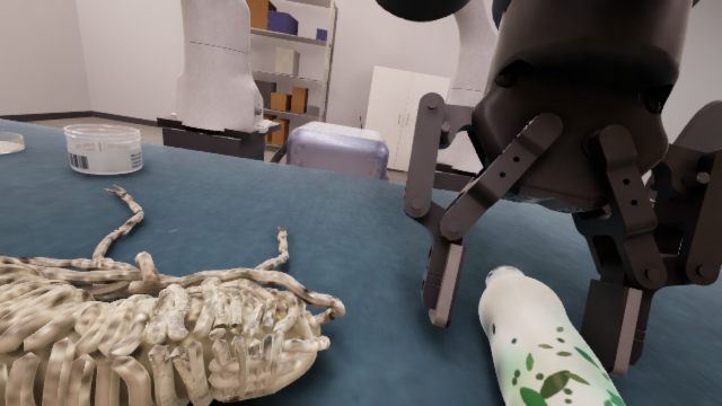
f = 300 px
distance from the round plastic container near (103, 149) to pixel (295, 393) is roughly 29.1 cm
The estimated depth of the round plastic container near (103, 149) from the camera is 27.2 cm.
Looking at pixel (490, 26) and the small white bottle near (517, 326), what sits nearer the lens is the small white bottle near (517, 326).
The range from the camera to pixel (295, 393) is 11.2 cm.
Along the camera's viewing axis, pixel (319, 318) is 13.7 cm out.
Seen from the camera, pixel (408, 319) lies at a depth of 16.0 cm.
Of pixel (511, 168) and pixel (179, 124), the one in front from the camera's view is pixel (511, 168).
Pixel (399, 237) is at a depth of 25.5 cm.
